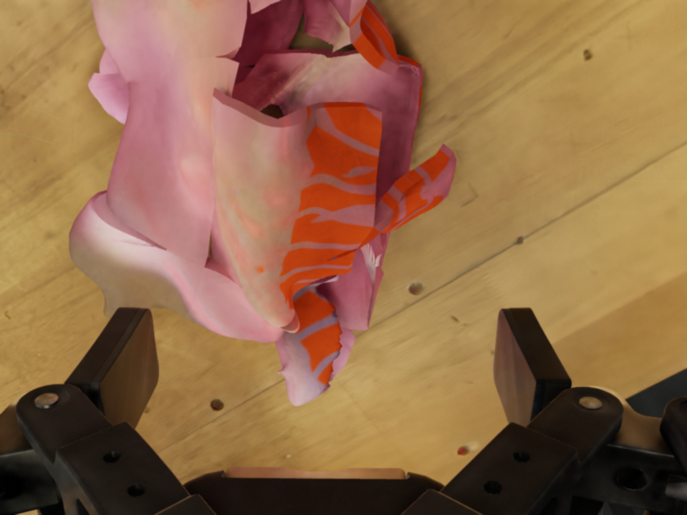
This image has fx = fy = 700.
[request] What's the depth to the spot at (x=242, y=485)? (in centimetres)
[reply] About 11.0 centimetres
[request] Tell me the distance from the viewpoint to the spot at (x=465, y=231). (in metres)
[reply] About 0.430 metres
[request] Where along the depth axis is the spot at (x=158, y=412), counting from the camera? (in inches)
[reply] About 19.1 inches
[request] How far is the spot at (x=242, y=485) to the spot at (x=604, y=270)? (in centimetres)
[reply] About 37.7 centimetres
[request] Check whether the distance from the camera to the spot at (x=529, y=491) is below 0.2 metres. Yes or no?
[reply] Yes
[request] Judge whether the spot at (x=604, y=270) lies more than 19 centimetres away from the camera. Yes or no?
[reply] Yes
